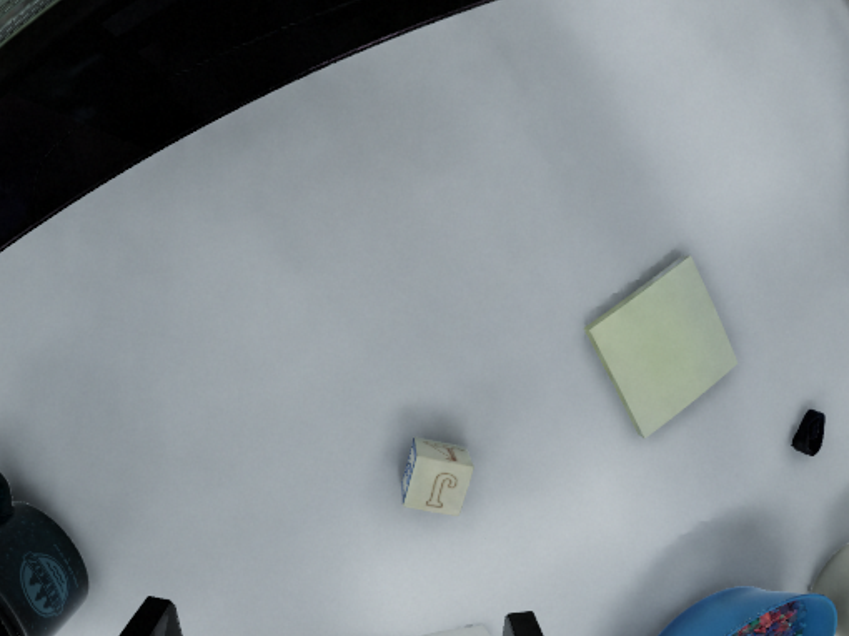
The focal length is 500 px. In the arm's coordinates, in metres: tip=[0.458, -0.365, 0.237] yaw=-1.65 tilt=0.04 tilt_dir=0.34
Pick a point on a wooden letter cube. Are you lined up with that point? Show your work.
Wooden letter cube: at (435, 465)
Where the gripper would land: (366, 441)
Error right in the image ≈ 0.035 m
Error up in the image ≈ -0.001 m
Image right, in the arm's axes = (cos(yaw), sin(yaw)) = (cos(-1.65), sin(-1.65)) = (-0.079, -0.997)
Image up, in the arm's axes = (-sin(yaw), cos(yaw)) = (0.997, -0.079)
Move = error right × image right + error up × image up = 0.035 × (-0.079, -0.997) + (-0.001) × (0.997, -0.079) = (-0.004, -0.035) m
New position = tip + move = (0.458, -0.365) + (-0.004, -0.035) = (0.454, -0.400) m
Distance to move = √((-0.004)² + (-0.035)²) = 0.035 m
Lined up (within 0.02 m)? 0.035 ≥ 0.02, so no
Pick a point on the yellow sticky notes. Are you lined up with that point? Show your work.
Yellow sticky notes: at (646, 333)
Where the gripper would land: (366, 441)
Error right in the image ≈ 0.155 m
Error up in the image ≈ 0.057 m
Image right, in the arm's axes = (cos(yaw), sin(yaw)) = (cos(-1.65), sin(-1.65)) = (-0.079, -0.997)
Image up, in the arm's axes = (-sin(yaw), cos(yaw)) = (0.997, -0.079)
Move = error right × image right + error up × image up = 0.155 × (-0.079, -0.997) + 0.057 × (0.997, -0.079) = (0.045, -0.159) m
New position = tip + move = (0.458, -0.365) + (0.045, -0.159) = (0.503, -0.524) m
Distance to move = √(0.045² + (-0.159)²) = 0.165 m
Lined up (within 0.02 m)? 0.165 ≥ 0.02, so no
